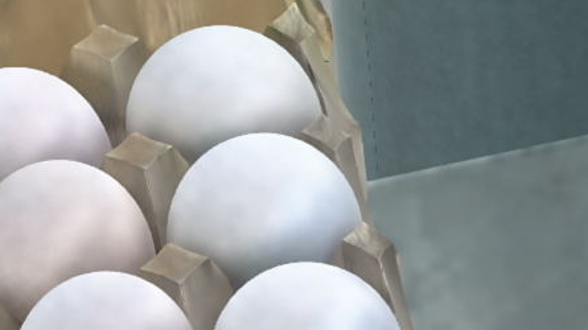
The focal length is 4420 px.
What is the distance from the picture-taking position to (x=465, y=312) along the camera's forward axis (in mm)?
1081

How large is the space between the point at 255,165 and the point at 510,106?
2.329 ft

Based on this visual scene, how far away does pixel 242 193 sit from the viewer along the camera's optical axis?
968mm

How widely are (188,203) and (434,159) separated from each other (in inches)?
28.83

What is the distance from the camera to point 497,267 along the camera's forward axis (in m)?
1.094

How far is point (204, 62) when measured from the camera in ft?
3.321

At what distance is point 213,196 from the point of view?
3.184 feet

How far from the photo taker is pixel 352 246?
0.970 m

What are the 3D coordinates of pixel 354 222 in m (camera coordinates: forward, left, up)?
(0.981, -0.013, -0.013)

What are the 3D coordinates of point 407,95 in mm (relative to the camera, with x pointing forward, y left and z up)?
(1695, -44, 27)

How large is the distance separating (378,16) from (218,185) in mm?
719

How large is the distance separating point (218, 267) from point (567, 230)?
0.519 feet

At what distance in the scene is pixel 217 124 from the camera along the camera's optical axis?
100.8cm

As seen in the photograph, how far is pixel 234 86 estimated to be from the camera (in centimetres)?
100.9

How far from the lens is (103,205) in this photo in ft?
3.203

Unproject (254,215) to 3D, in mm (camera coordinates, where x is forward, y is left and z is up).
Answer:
(966, 9, -11)
